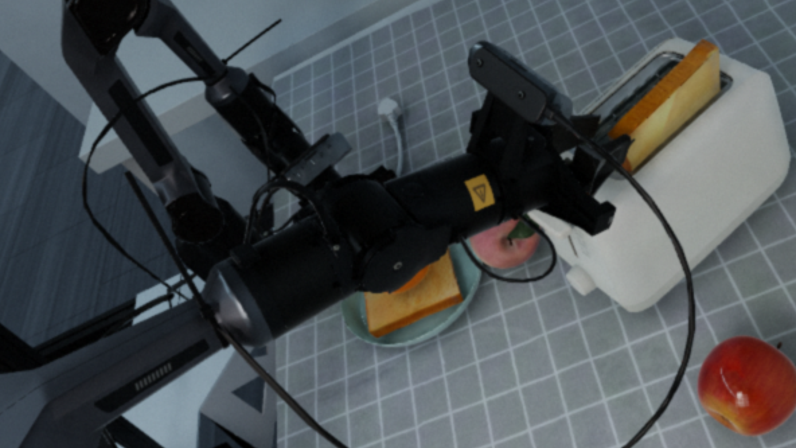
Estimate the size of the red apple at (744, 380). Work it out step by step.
Physical size ≈ 7.8 cm
Endpoints: (722, 341), (773, 429)
Size in the image = sqrt((773 - 722)^2 + (429 - 341)^2) = 102 px
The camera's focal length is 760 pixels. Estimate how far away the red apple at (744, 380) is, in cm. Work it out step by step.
Distance = focal length * physical size / size in the image = 760 * 7.8 / 102 = 58.1 cm
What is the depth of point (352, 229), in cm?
46.3
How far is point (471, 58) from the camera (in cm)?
52.6
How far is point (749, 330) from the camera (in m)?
0.697
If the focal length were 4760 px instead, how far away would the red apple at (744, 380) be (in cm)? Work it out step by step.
Distance = focal length * physical size / size in the image = 4760 * 7.8 / 102 = 364.0 cm
